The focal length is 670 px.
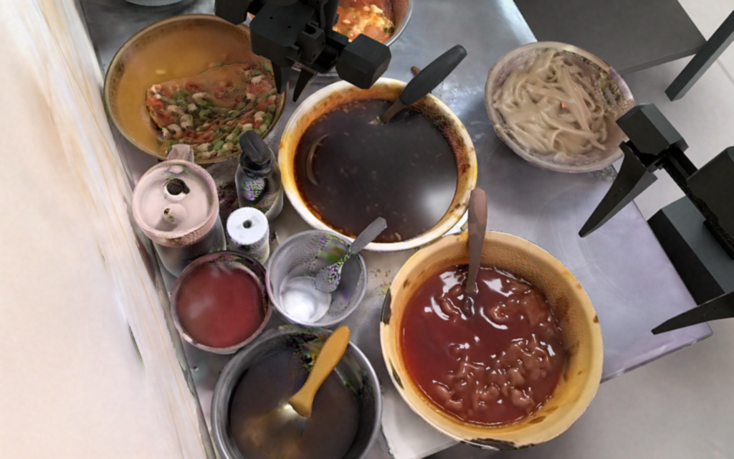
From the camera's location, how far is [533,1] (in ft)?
5.807

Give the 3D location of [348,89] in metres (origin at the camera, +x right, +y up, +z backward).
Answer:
(-0.023, 0.170, -0.811)

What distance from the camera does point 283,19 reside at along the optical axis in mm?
639

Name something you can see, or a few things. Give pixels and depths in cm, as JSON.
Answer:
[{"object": "black handled ladle", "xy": [427, 80], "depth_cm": 79.8}, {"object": "dark bottle", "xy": [264, 168], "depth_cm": 71.0}, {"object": "small grey spoon", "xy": [323, 280], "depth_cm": 74.9}, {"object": "plain cooked noodles", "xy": [545, 84], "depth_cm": 84.0}, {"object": "pink-topped container", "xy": [188, 221], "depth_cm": 65.5}]

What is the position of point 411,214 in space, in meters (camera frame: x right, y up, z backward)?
(0.051, 0.018, -0.771)

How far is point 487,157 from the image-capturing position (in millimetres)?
866

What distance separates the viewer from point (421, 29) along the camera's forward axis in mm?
942

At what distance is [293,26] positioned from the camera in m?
0.637

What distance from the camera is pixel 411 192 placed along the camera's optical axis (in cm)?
78.3

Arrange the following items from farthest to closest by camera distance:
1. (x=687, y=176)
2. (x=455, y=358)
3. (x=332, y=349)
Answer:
(x=455, y=358), (x=332, y=349), (x=687, y=176)

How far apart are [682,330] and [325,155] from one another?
472 millimetres

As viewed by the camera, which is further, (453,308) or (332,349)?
(453,308)

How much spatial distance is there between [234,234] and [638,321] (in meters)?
0.481

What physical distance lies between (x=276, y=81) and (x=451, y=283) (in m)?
0.301

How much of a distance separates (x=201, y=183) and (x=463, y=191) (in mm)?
294

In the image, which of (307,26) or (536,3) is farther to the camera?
(536,3)

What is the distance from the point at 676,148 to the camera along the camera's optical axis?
0.486 m

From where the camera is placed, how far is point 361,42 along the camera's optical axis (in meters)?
0.691
